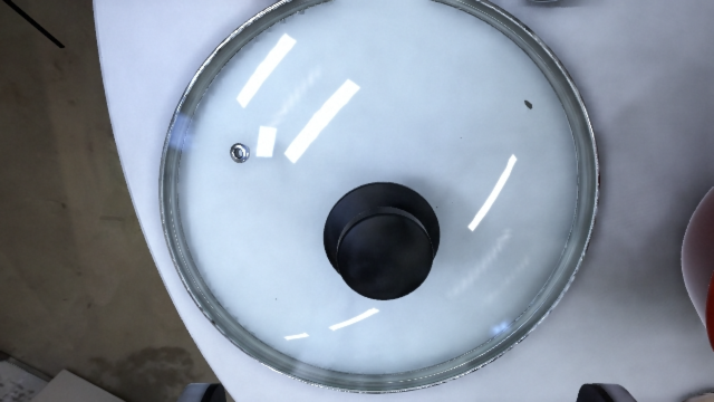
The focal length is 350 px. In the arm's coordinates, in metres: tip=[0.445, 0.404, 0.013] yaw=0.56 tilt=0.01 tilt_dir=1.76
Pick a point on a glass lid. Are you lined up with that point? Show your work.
Glass lid: pixel (287, 158)
Where the gripper would land: (378, 247)
Gap right in the image ≈ -0.044 m
Gap up in the image ≈ 0.033 m
Image right, in the arm's axes = (cos(yaw), sin(yaw)) = (cos(0.56), sin(0.56)) = (0.847, 0.531)
Image up, in the arm's axes = (-sin(yaw), cos(yaw)) = (-0.531, 0.847)
Move = gap right * image right + gap up * image up = -0.044 * (0.847, 0.531) + 0.033 * (-0.531, 0.847) = (-0.055, 0.005) m
Goal = tip + move = (0.445, 0.404) + (-0.055, 0.005) = (0.390, 0.409) m
Distance to move = sqrt((-0.055)^2 + 0.005^2) = 0.055 m
Lined up (within 0.02 m)? 0.055 >= 0.02, so no
